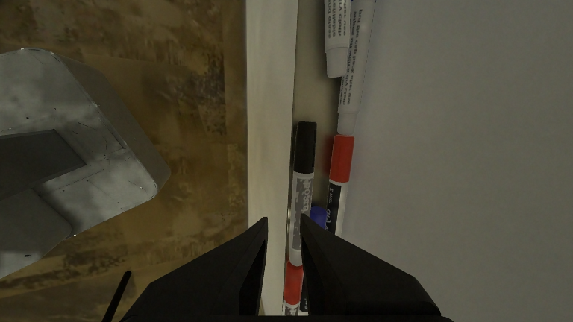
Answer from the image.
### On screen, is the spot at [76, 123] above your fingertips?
Yes

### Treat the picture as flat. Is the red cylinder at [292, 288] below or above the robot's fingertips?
Below

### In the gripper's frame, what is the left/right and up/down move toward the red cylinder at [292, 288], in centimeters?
0.8 centimeters right; 9.6 centimeters down

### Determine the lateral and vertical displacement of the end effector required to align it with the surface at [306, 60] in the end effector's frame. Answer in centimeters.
1.7 centimeters right; 11.0 centimeters up

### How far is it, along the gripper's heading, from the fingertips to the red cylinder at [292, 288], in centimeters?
2.9 centimeters

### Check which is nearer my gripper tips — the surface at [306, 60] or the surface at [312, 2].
The surface at [306, 60]

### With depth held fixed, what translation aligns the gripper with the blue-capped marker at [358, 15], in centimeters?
5.3 centimeters right; 13.8 centimeters up

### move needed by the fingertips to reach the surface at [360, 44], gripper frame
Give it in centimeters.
5.7 centimeters right; 11.9 centimeters up; 5.0 centimeters forward

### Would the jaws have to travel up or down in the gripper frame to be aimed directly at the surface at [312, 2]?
Up

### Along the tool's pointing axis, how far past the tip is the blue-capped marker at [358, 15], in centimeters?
5.1 centimeters

